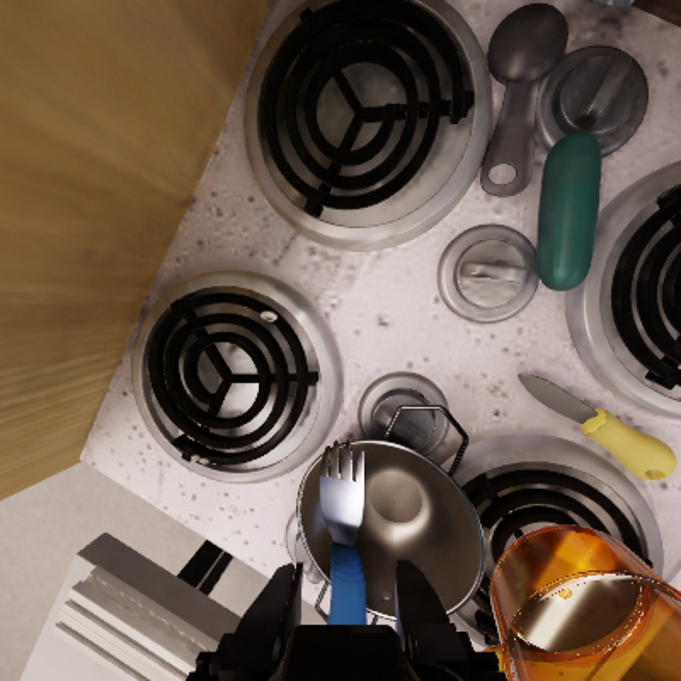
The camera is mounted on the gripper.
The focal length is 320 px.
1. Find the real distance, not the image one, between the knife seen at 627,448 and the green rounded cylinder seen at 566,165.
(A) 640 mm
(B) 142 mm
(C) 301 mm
(B)
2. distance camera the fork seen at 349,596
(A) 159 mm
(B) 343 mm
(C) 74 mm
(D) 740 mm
(A)
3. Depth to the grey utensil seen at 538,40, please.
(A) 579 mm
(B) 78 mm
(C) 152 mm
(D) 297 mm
(C)
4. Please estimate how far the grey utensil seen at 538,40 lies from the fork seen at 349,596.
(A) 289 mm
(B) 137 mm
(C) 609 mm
(A)
